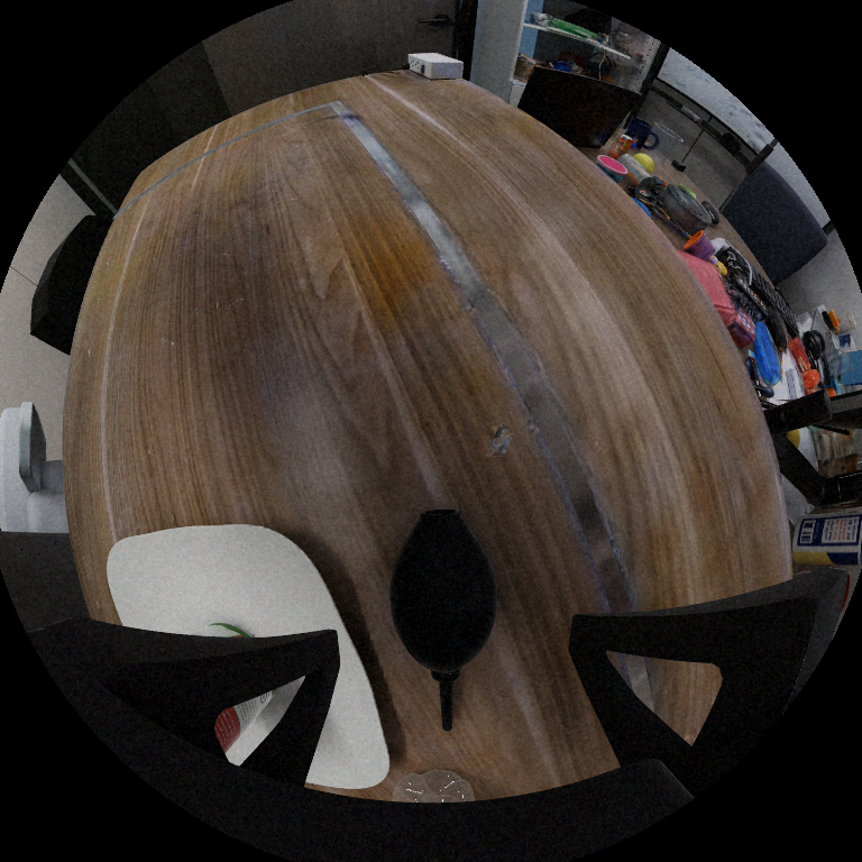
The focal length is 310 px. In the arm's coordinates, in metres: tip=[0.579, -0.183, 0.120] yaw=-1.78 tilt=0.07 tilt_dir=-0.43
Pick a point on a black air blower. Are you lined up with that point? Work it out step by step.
Black air blower: at (434, 566)
Going straight down, the gripper lands at: (449, 610)
Error right in the picture ≈ -0.005 m
Error up in the picture ≈ 0.019 m
Picture right, in the arm's axes = (cos(yaw), sin(yaw)) = (cos(-1.78), sin(-1.78)) = (-0.208, -0.978)
Picture up, in the arm's axes = (-sin(yaw), cos(yaw)) = (0.978, -0.208)
Move = error right × picture right + error up × picture up = -0.005 × (-0.208, -0.978) + 0.019 × (0.978, -0.208) = (0.020, 0.001) m
Target = tip + move = (0.579, -0.183) + (0.020, 0.001) = (0.599, -0.182) m
Length of the move = √(0.020² + 0.001²) = 0.02002 m
Lined up (within 0.02 m)? 0.02002 ≥ 0.02, so no
